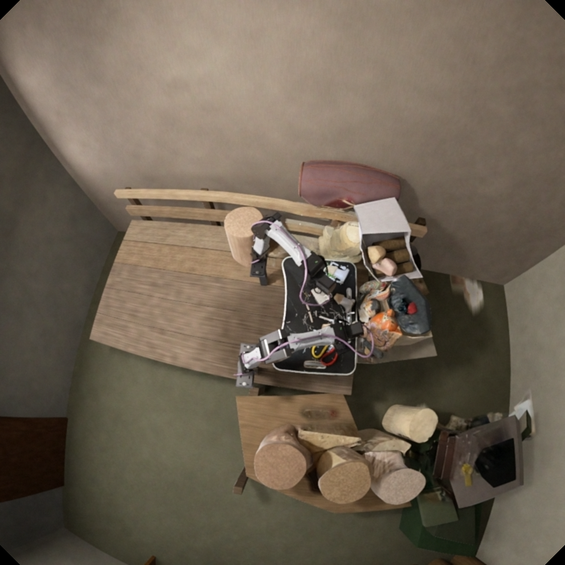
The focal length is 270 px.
- Give the depth of point (162, 451) relative to the camera. (in m) Format: JSON
- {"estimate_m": 1.83}
- Between the log seen at (350, 478) and point (147, 293), how far is it, in m? Format: JSON
- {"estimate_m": 1.72}
- What is the depth value of the log seen at (350, 478), in m? Format: JSON
- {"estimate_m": 1.07}
